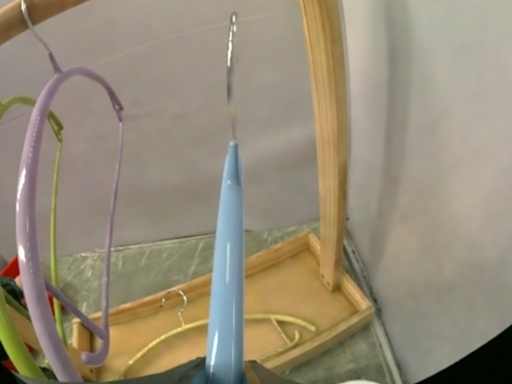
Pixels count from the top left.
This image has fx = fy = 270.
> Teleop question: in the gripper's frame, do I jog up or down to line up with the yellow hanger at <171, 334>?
down
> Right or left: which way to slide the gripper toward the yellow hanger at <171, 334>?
left
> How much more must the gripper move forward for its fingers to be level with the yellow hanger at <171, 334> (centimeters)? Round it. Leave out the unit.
30
